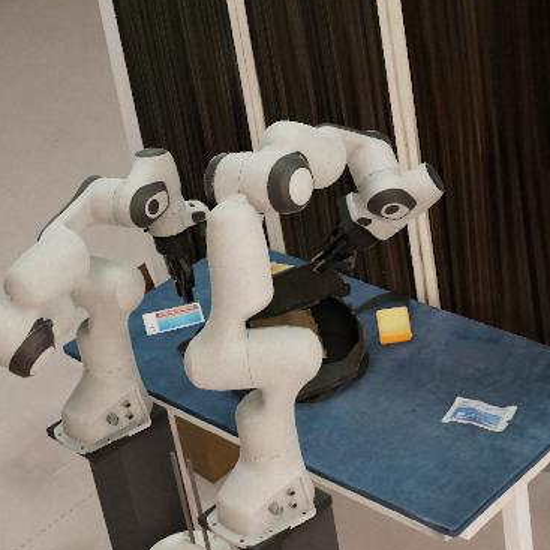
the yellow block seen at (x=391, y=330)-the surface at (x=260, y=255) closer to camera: The surface at (x=260, y=255)
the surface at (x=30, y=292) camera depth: 2.89 m
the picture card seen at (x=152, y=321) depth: 3.73 m
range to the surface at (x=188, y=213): 3.23 m
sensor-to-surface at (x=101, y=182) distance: 3.17 m
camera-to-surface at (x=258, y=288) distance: 2.81 m
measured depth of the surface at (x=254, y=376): 2.86 m
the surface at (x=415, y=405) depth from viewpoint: 3.29 m
